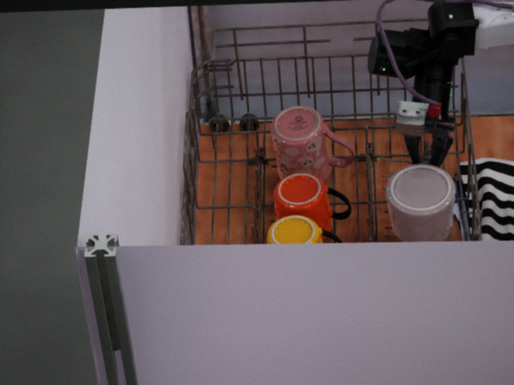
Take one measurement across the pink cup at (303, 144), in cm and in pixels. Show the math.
Physical size ~ 11.3 cm
Endpoints: (274, 150), (342, 137)
Size in the image = sqrt((342 - 274)**2 + (150 - 137)**2) = 69 px
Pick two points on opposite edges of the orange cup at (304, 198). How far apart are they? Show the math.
Physical size ~ 13.1 cm
Endpoints: (273, 192), (351, 209)
Size in the image = sqrt((351 - 273)**2 + (209 - 192)**2) = 80 px
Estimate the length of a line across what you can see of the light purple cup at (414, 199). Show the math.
Physical size ~ 10.0 cm
Endpoints: (387, 200), (455, 198)
Size in the image = sqrt((455 - 387)**2 + (200 - 198)**2) = 68 px
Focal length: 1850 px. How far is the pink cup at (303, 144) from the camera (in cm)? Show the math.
Depth = focal length * physical size / size in the image = 1850 * 11.3 / 69 = 303.0 cm
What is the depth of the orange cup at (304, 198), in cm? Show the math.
Depth = focal length * physical size / size in the image = 1850 * 13.1 / 80 = 302.9 cm
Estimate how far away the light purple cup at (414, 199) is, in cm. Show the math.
Depth = focal length * physical size / size in the image = 1850 * 10.0 / 68 = 272.1 cm
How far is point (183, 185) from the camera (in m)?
2.968
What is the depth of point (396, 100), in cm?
328.6
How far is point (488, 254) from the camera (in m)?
1.761
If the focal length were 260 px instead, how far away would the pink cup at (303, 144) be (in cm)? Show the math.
Depth = focal length * physical size / size in the image = 260 * 11.3 / 69 = 42.6 cm
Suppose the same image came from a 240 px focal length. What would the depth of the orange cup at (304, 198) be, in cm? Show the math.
Depth = focal length * physical size / size in the image = 240 * 13.1 / 80 = 39.3 cm
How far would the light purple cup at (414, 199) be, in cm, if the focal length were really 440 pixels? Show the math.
Depth = focal length * physical size / size in the image = 440 * 10.0 / 68 = 64.7 cm
